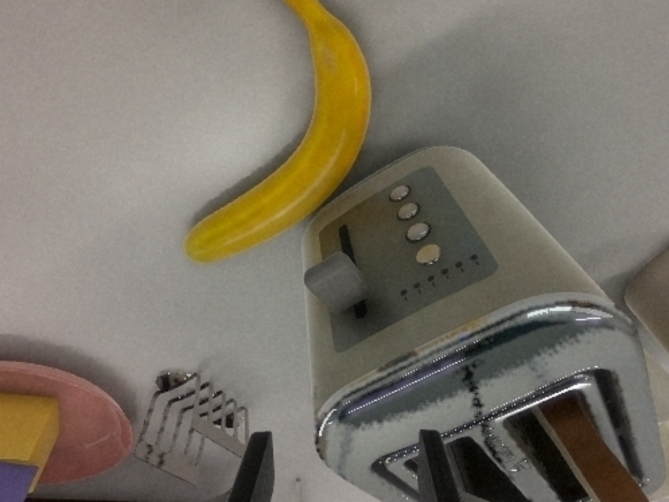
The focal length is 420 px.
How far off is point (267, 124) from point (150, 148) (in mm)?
78

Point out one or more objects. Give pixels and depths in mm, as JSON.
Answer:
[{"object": "yellow cube", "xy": [6, 421], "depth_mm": 374}, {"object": "silver metal rack", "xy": [177, 467], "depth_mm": 405}, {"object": "yellow banana", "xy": [319, 163], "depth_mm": 260}]

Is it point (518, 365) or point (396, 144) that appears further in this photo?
point (396, 144)

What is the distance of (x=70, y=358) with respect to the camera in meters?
0.384

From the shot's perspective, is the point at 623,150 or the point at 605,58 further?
the point at 623,150

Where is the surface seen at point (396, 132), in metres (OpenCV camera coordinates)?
(0.043, -0.082, 0.290)

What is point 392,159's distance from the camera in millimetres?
301

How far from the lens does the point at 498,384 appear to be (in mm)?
163

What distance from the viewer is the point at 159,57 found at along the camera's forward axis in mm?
250

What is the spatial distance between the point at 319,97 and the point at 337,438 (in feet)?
0.606

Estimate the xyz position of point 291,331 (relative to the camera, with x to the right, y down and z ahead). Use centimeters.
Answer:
(-4.1, 7.7, 39.5)

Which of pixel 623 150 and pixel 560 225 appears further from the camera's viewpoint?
pixel 560 225

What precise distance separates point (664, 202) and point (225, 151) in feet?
1.200

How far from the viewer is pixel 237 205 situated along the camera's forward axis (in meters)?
0.285

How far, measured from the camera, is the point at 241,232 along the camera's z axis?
0.284 metres

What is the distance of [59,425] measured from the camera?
0.431 metres

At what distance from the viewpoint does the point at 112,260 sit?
1.075ft

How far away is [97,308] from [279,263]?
157mm
